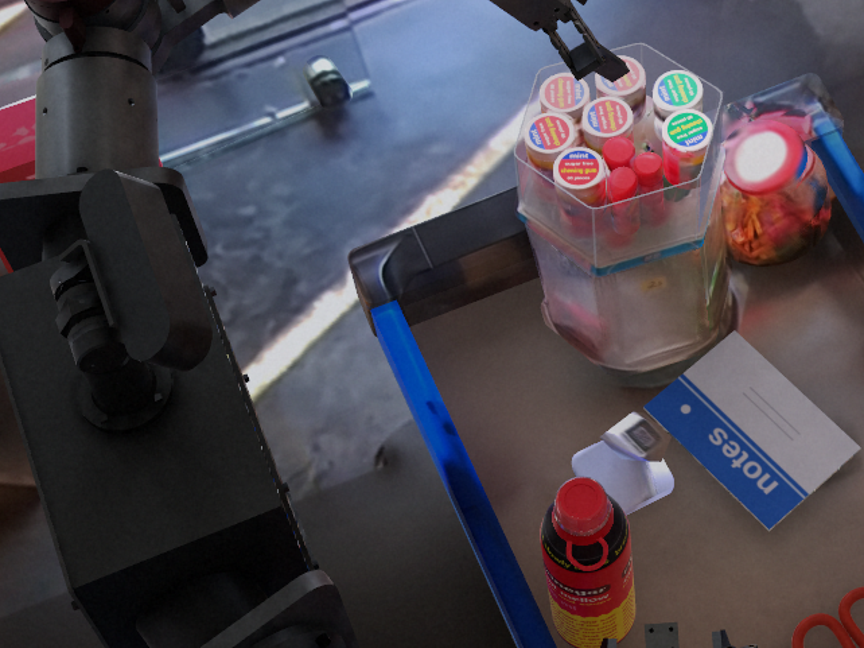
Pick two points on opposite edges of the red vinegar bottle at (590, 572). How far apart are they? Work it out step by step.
True span ~ 8.2 cm
Endpoints: (546, 578), (632, 567)
Apparent span = sqrt((632 - 546)**2 + (578 - 567)**2) = 87 px
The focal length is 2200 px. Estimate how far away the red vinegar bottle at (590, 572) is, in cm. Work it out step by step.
Depth = focal length * true span / apparent span = 2200 * 8.2 / 87 = 207.4 cm
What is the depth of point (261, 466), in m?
1.617
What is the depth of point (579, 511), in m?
1.972
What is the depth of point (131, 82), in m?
1.876
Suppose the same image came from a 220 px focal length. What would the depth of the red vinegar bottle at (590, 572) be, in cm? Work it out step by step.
Depth = focal length * true span / apparent span = 220 * 8.2 / 87 = 20.7 cm
